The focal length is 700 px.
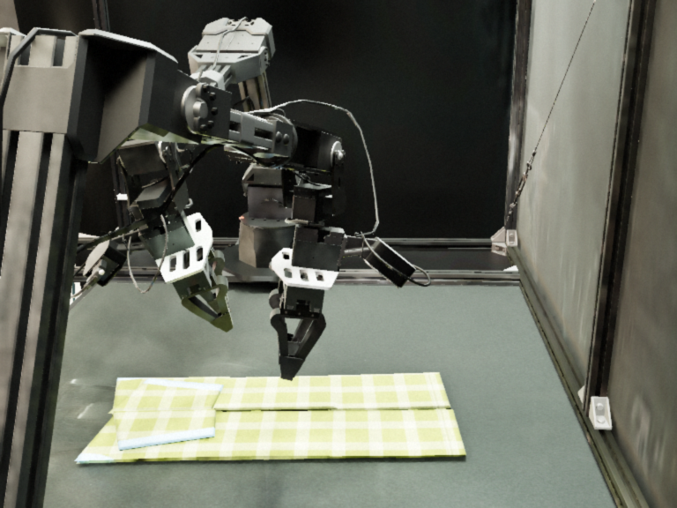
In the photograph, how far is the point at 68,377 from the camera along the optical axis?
92.7 cm

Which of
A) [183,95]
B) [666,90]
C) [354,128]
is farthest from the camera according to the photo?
[354,128]

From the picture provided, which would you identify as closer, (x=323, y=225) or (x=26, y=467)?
(x=26, y=467)

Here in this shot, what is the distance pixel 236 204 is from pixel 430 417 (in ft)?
2.435

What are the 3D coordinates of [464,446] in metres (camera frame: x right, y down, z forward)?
(0.138, 0.211, 0.771)

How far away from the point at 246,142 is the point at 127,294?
76.0 centimetres

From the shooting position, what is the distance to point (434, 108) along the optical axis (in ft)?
4.245

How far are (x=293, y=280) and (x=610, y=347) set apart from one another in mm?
359

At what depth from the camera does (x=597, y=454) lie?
74.5cm

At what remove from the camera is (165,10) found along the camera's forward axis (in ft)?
4.169

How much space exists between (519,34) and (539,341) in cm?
55.2

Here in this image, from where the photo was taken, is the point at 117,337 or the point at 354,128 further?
the point at 354,128

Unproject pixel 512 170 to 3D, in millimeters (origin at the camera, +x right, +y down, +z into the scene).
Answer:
(324, -155, 1309)

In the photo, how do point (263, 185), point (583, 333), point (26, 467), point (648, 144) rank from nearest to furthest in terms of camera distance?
point (26, 467), point (648, 144), point (583, 333), point (263, 185)

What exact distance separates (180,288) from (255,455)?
194mm

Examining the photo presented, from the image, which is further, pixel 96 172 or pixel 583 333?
pixel 96 172

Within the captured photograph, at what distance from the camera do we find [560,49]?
102.1cm

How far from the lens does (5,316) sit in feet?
1.107

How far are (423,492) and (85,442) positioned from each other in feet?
1.245

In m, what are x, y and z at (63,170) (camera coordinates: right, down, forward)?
(-0.131, -0.040, 0.334)

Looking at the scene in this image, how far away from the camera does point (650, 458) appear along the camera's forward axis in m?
0.654

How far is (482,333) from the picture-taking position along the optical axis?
103.0 centimetres

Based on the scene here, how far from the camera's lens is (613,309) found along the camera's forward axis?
743 millimetres
